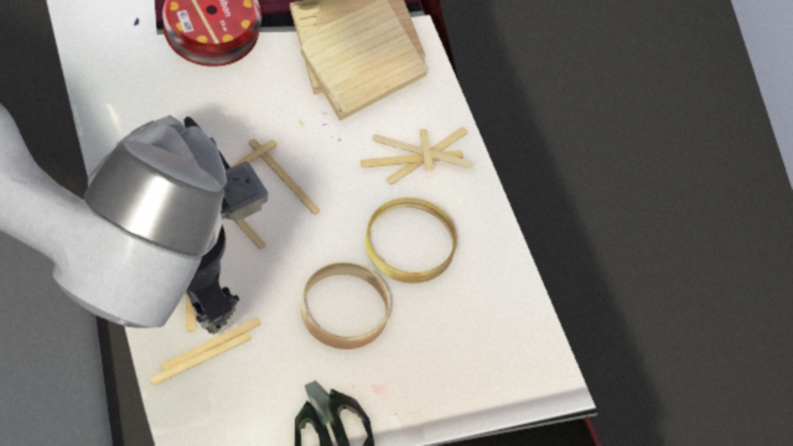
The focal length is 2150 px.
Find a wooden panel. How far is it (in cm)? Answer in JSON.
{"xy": [362, 51], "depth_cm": 236.2}
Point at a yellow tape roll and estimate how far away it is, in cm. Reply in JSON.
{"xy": [429, 208], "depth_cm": 227.8}
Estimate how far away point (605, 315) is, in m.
3.061
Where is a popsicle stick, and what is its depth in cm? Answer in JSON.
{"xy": [186, 356], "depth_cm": 216.2}
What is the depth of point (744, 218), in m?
3.174
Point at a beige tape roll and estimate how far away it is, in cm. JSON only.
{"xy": [319, 335], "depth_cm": 218.1}
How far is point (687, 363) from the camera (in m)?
3.036
